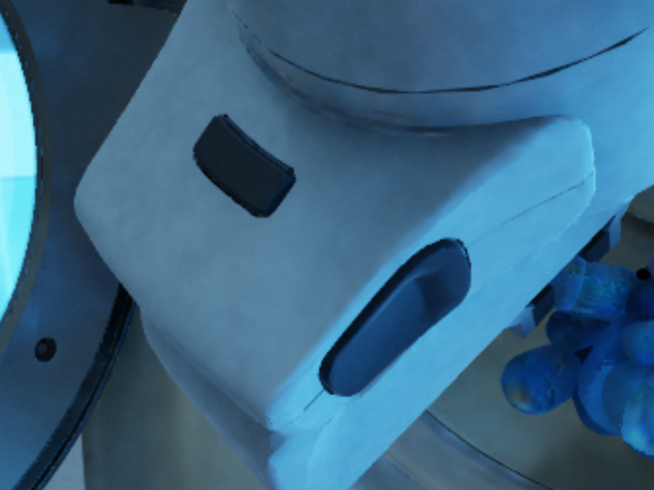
Question: Tell me how far it is between the point at 238,127 and the blue plush toy at 602,329. Measure in centimeters.
Answer: roughly 16.9 centimeters

Question: Compared with the point at 540,477, is the point at 542,8 farther from the camera?
Answer: no

Question: Say which is nearer to the lens: the blue plush toy at 602,329 or the point at 238,127.
Answer: the point at 238,127

Question: Find the distance between the point at 411,428 and the camera. Measure in centimeters.
Answer: roughly 30.3 centimeters

